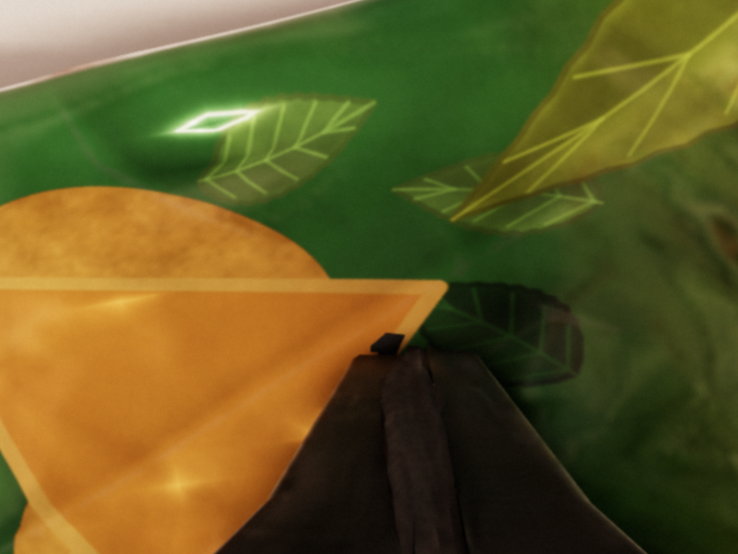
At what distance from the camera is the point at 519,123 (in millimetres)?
80

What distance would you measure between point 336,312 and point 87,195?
25 mm

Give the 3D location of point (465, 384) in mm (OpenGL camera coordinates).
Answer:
(7, -8, -71)

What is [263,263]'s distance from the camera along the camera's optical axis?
0.083 m

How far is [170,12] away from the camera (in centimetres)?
14.0

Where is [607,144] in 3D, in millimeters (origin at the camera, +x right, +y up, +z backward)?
(19, 11, -80)

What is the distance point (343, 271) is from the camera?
0.266 ft

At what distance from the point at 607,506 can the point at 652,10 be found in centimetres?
3.9

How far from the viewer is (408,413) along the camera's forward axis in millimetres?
61

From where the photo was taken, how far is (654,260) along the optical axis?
8.0cm

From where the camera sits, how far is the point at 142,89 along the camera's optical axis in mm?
88

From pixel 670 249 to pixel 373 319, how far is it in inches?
0.97

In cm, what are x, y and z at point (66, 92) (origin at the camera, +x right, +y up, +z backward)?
(-2.7, 1.7, -9.0)

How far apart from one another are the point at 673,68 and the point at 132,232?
0.047 metres

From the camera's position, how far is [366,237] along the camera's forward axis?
0.081 metres

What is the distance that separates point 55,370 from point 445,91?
0.041m

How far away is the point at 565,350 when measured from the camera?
0.259ft
